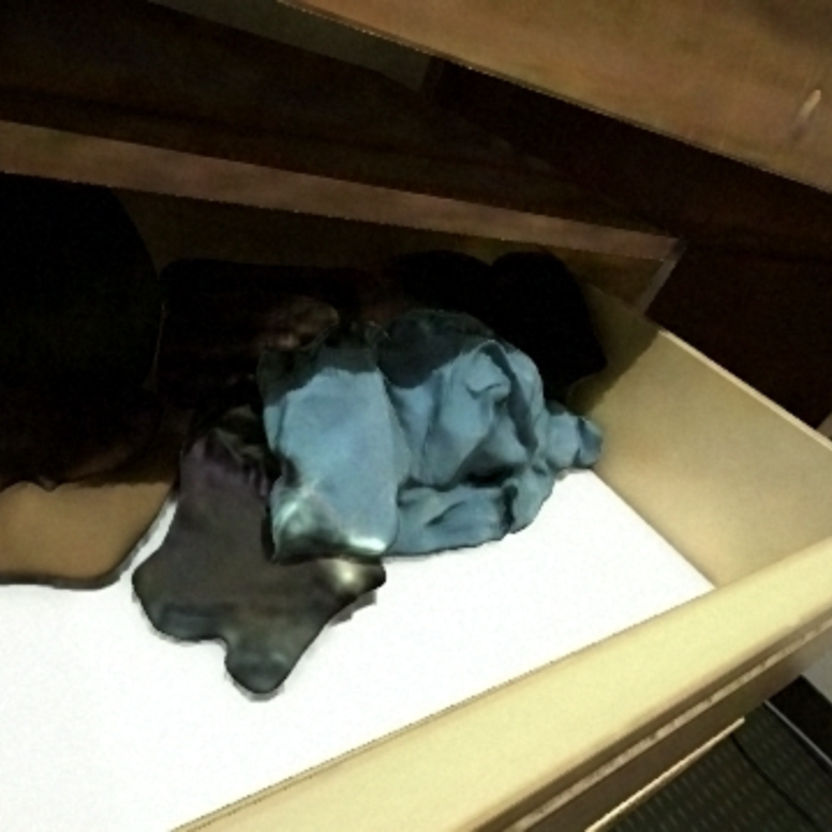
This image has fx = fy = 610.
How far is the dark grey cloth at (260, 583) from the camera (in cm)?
33.6
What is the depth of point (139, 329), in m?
0.37
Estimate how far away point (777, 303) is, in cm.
110.9
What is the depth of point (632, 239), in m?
0.47
